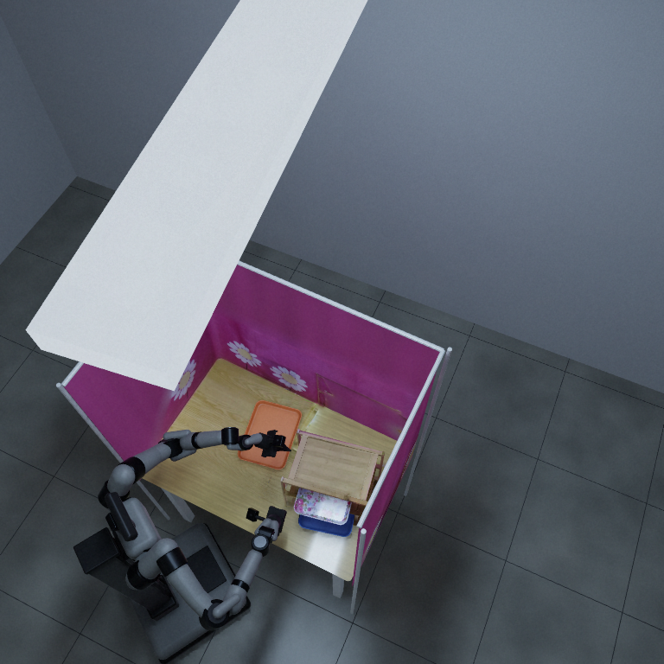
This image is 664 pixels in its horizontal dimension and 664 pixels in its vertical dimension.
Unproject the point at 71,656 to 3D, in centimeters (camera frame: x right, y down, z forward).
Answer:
(-126.2, 157.2, 323.4)

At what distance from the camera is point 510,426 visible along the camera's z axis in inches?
150.45

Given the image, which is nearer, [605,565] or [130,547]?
[130,547]

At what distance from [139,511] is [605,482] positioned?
254.5 cm

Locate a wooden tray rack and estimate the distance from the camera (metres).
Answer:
(333, 466), 2.638 metres

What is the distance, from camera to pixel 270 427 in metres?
3.033

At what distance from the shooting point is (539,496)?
3.616 meters

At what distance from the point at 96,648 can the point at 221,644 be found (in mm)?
609

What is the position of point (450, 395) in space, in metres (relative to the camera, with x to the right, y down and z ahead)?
(0.698, 0.373, 3.922)

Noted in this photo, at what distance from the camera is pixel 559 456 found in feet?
12.242

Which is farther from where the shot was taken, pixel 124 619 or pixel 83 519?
pixel 83 519

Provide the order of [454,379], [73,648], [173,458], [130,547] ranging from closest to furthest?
[130,547] → [173,458] → [73,648] → [454,379]

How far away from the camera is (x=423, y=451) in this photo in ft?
12.298

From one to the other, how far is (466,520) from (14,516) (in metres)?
2.417

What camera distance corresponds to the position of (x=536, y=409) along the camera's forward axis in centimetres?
387.4

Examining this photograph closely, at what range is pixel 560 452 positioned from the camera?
12.275 ft

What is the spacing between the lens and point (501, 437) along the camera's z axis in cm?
379.0

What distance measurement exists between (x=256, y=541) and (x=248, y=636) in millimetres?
1186
